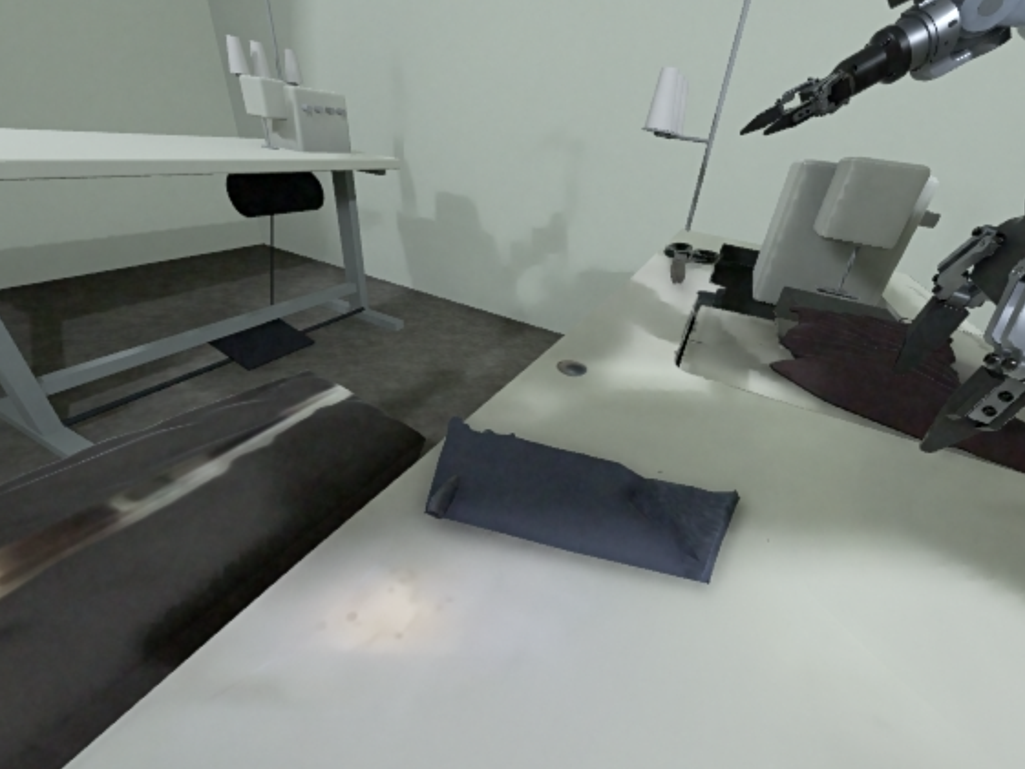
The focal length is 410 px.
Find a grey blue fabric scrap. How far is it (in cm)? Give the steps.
Pixel: (656, 541)
Edge pixels: (437, 465), (723, 540)
Apparent size = sqrt((723 - 437)^2 + (540 - 465)^2) = 296 px
Actual size ≈ 15.4 cm
Depth = focal length * actual size / apparent size = 410 * 15.4 / 296 = 21.3 cm
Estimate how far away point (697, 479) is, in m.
0.253
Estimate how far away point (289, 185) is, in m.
1.586
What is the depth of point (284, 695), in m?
0.138
